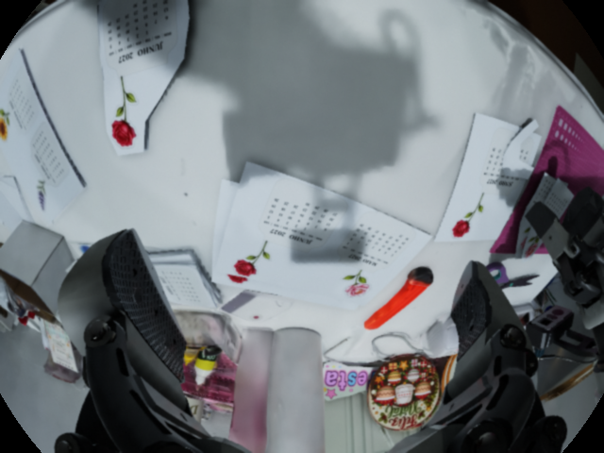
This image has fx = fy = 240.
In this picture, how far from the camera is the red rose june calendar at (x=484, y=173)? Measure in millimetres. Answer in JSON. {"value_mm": 188}
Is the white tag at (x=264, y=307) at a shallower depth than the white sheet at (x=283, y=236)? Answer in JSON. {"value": false}
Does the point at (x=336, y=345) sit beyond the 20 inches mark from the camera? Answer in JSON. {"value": false}
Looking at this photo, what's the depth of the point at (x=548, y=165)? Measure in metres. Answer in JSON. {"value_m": 0.172}
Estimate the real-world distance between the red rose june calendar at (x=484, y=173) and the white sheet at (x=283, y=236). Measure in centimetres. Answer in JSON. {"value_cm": 22.1}
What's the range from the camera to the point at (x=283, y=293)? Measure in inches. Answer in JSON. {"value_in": 12.0}
